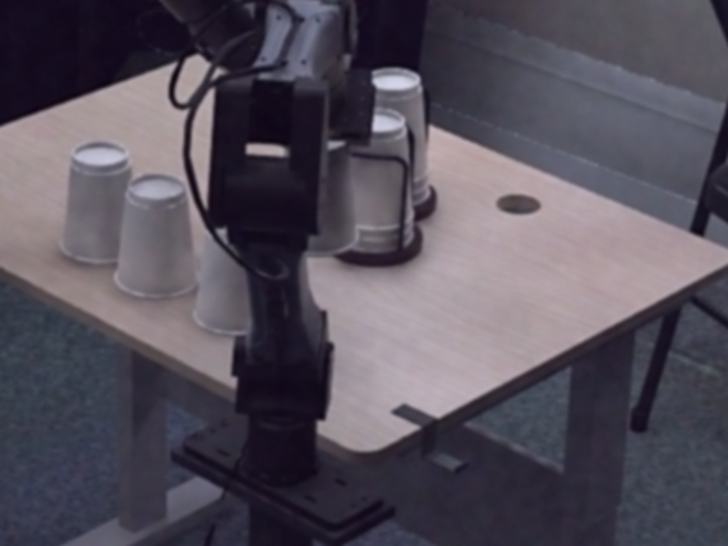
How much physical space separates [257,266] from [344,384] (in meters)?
0.422

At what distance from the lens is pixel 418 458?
312.3 cm

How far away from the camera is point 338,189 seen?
2606 millimetres

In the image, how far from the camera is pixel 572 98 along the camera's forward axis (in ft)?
14.523

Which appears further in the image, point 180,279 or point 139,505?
point 139,505

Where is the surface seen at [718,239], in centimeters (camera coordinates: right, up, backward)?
(56.9, 5.4, -431.7)

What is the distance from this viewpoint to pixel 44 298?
2.804 metres

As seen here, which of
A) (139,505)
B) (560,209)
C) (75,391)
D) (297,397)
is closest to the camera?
(297,397)

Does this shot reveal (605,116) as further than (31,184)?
Yes

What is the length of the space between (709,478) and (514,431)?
0.944ft

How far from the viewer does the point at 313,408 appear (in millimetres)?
2405

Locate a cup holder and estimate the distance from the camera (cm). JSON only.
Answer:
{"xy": [386, 257], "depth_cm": 285.9}

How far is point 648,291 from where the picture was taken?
9.307 ft

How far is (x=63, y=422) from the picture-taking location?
380.2 centimetres

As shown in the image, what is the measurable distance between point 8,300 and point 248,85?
6.577 feet

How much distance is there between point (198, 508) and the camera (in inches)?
140.28

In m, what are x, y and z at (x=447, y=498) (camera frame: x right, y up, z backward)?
(0.097, -0.260, -3.110)

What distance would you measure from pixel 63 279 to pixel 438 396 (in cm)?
44.7
